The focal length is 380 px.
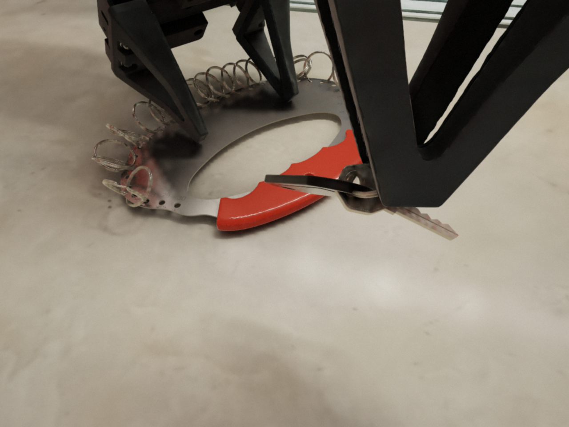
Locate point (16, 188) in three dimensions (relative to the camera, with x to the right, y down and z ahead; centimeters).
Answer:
(-16.5, -1.5, 23.5)

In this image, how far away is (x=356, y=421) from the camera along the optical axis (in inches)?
5.49

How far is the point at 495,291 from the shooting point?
171 millimetres

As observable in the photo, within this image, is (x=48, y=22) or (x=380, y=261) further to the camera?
(x=48, y=22)

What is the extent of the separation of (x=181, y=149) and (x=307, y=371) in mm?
157

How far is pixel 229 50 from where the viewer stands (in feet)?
1.117

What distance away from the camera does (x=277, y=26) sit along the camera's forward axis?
243 mm

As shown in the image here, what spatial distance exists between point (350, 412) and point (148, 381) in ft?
0.263

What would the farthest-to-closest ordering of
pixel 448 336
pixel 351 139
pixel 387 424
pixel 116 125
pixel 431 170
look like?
1. pixel 116 125
2. pixel 351 139
3. pixel 448 336
4. pixel 387 424
5. pixel 431 170

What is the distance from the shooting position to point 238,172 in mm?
233

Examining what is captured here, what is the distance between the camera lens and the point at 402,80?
0.228 ft

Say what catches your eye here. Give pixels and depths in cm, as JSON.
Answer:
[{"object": "keyring", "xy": [179, 153], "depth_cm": 24.0}, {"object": "keys", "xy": [368, 199], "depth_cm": 10.3}]

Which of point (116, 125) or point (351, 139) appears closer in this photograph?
point (351, 139)

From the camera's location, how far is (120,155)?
0.822 ft

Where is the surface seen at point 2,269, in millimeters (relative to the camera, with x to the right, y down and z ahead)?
(-144, 29, 194)

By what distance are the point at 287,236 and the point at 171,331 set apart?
0.072 meters

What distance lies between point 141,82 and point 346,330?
0.195m

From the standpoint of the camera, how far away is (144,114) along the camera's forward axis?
28.0 cm
